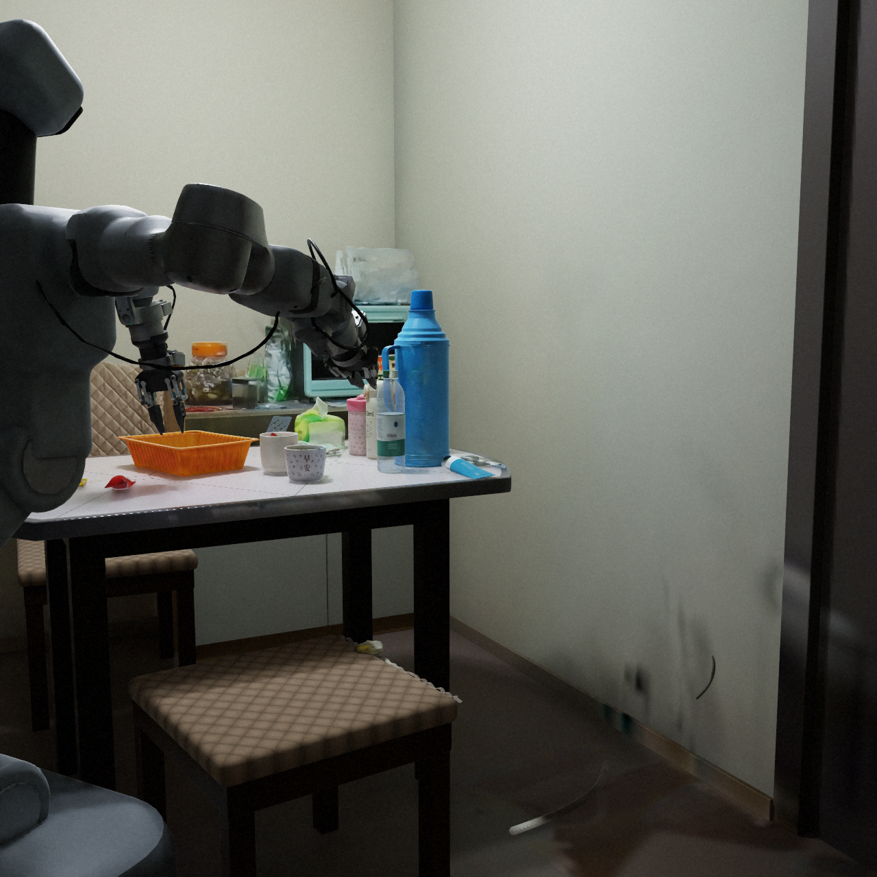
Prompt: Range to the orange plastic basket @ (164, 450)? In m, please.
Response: Approximately 2.06 metres.

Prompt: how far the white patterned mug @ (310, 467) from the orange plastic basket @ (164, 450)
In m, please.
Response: Approximately 0.33 metres.

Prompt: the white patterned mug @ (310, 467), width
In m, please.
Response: Approximately 0.08 metres.

